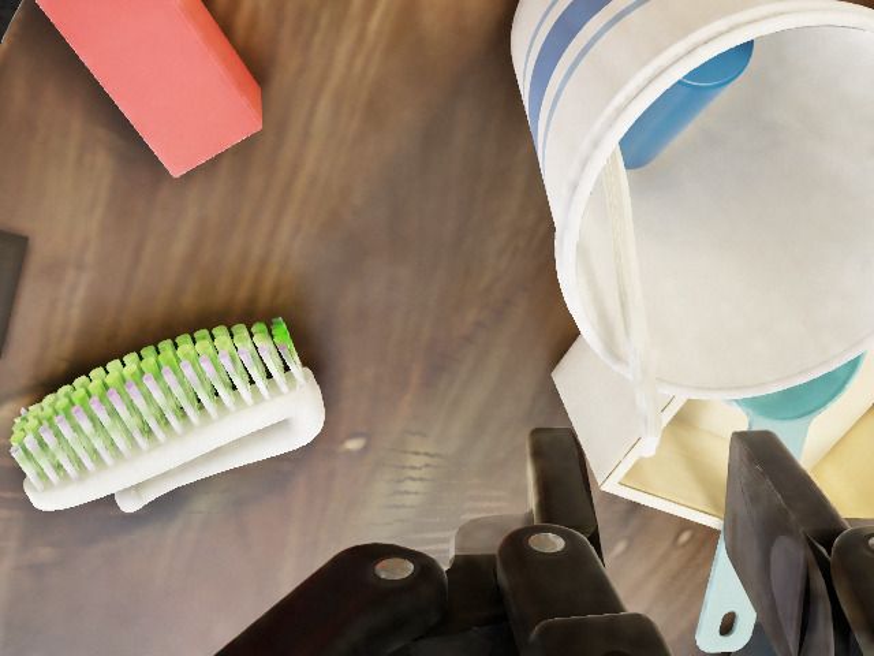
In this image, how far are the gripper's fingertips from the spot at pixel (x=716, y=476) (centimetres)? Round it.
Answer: 21 centimetres
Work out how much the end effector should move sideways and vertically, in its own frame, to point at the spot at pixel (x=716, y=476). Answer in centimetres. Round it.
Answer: right 6 centimetres, then down 8 centimetres
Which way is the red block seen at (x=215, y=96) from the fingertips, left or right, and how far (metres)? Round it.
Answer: left 0.09 metres
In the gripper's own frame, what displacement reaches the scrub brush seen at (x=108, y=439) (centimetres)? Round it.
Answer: left 15 centimetres, then down 6 centimetres, then forward 17 centimetres
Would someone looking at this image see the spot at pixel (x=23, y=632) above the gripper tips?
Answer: no
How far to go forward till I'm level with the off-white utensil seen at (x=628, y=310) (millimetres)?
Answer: 55 millimetres
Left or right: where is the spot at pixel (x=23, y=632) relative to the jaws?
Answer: left
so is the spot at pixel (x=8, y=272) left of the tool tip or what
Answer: yes
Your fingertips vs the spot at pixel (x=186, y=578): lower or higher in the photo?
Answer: higher
